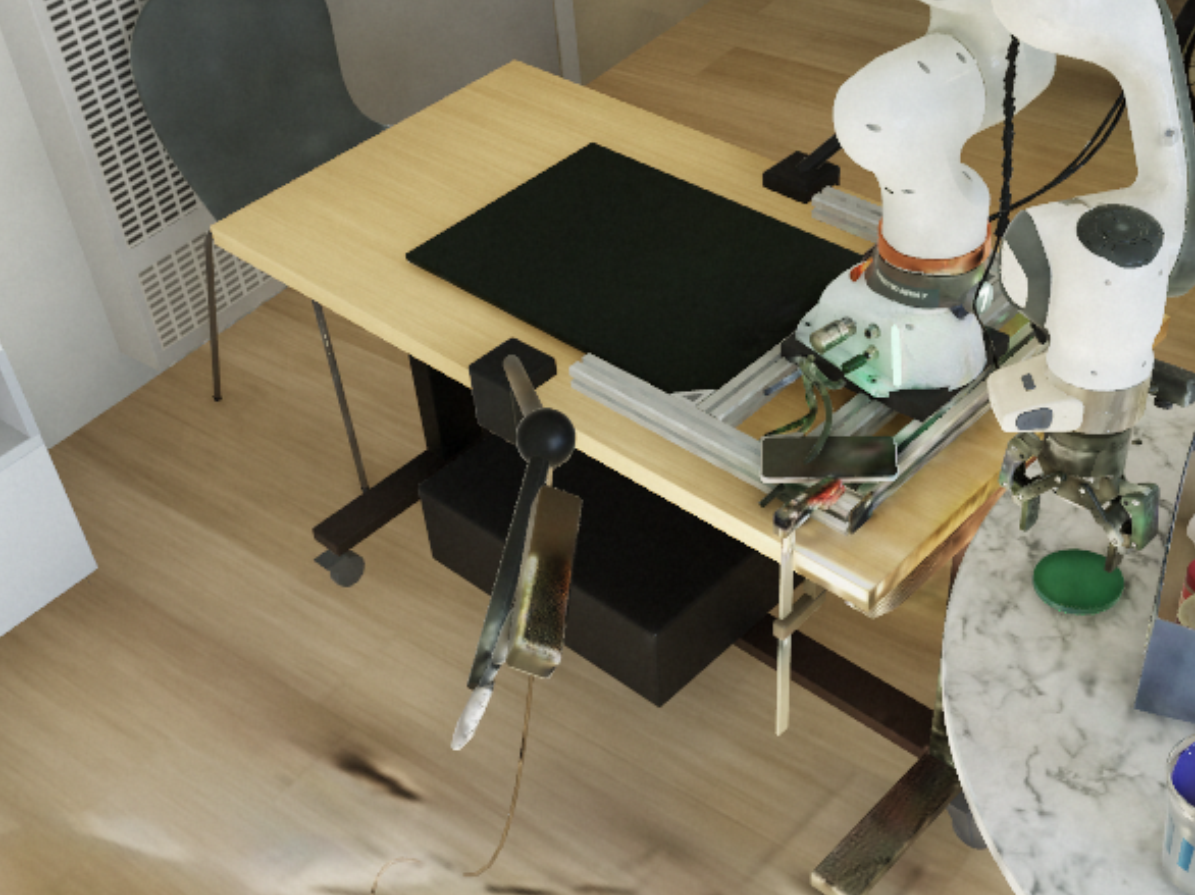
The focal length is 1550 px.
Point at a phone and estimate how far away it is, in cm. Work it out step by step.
Position in the image: (782, 459)
Opposite edges: (761, 459), (896, 459)
Span in pixels = 896 - 761 = 135 px
Real span ≈ 14.6 cm
Distance = focal length * real span / span in pixels = 1550 * 14.6 / 135 = 167.6 cm
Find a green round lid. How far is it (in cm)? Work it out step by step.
Position in the image: (1059, 573)
Opposite edges: (1031, 582), (1123, 582)
Span in pixels = 1123 - 1031 = 92 px
Real span ≈ 8.8 cm
Distance = focal length * real span / span in pixels = 1550 * 8.8 / 92 = 148.3 cm
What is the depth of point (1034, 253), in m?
1.30
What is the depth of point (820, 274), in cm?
198.4
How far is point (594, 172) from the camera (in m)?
2.20
